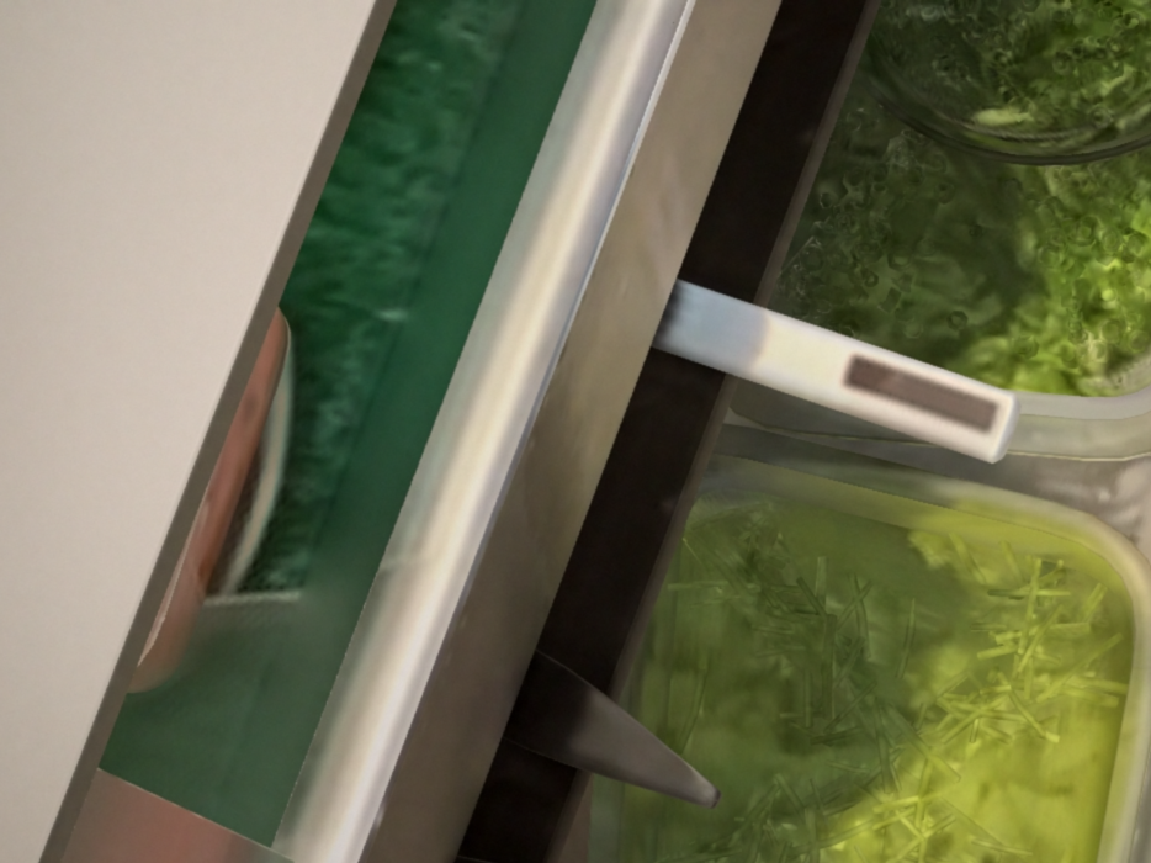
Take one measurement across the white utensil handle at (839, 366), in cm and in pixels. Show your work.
True size ≈ 2.1 cm
Opposite edges: (826, 406), (849, 338)
Apparent size = sqrt((849 - 826)^2 + (406 - 338)^2) = 72 px
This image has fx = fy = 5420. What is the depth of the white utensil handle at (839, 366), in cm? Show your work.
Depth = focal length * true size / apparent size = 5420 * 2.1 / 72 = 158.1 cm
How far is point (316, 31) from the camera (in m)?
1.234
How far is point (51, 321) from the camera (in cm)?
123.1
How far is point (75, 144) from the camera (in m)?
1.238
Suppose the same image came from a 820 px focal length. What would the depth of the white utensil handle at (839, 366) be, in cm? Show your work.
Depth = focal length * true size / apparent size = 820 * 2.1 / 72 = 23.9 cm
